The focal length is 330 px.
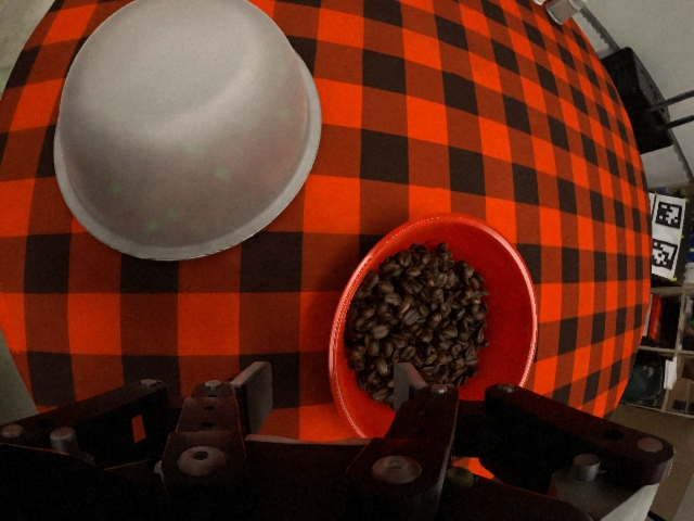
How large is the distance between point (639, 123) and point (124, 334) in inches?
67.16

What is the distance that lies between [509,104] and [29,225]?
44.0 cm

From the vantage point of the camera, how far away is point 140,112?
0.390 feet

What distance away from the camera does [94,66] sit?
0.109 meters

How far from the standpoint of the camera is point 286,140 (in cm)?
17.7

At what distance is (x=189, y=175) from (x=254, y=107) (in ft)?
0.146

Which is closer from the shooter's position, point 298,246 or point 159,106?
point 159,106

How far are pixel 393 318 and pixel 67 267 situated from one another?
0.219 m

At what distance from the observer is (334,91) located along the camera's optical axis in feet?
0.763

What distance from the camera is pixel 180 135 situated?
5.02 inches

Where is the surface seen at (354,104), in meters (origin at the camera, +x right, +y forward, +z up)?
(0.005, 0.237, 0.120)

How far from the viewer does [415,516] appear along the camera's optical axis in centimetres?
3.1

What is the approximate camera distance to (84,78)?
0.108 m

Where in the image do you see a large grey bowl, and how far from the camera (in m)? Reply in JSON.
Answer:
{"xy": [167, 172], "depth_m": 0.135}

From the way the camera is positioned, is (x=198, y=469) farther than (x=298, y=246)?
No

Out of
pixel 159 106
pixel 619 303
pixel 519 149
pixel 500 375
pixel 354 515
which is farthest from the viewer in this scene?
pixel 619 303

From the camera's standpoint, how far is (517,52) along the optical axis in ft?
1.044

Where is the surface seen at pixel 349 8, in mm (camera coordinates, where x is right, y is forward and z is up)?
(2, 242, 229)
